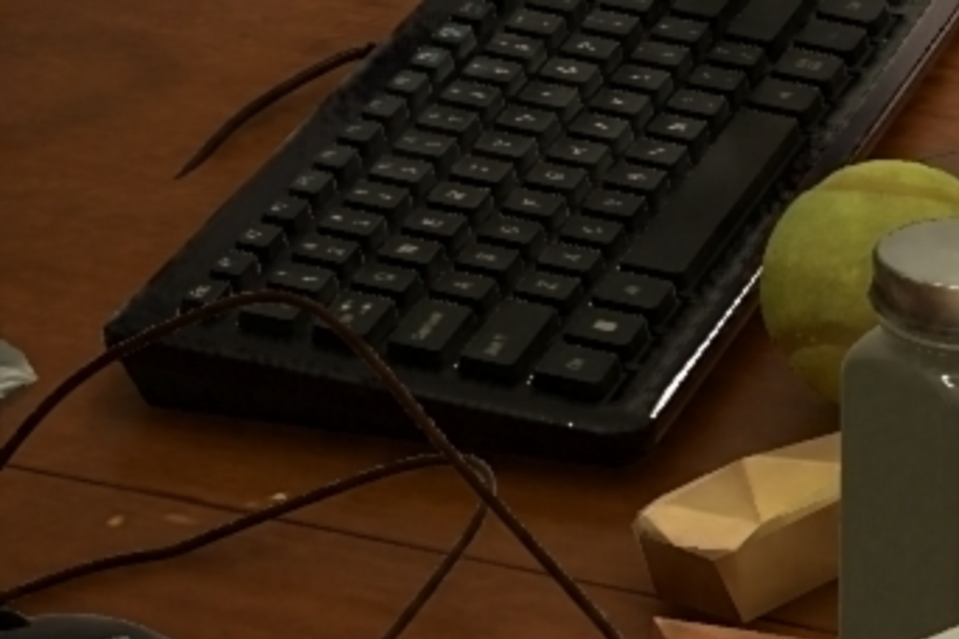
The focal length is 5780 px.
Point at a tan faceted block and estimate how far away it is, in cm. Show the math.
Location: (724, 564)
Endpoints: (726, 465), (787, 602)
Size in the image = √((787 - 726)² + (602 - 465)²) = 150 px
Physical size ≈ 3.5 cm
Distance from the camera = focal length × physical size / size in the image = 5780 × 3.5 / 150 = 134.9 cm
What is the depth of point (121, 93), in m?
1.620
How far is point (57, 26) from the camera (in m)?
1.664
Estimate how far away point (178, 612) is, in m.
1.338
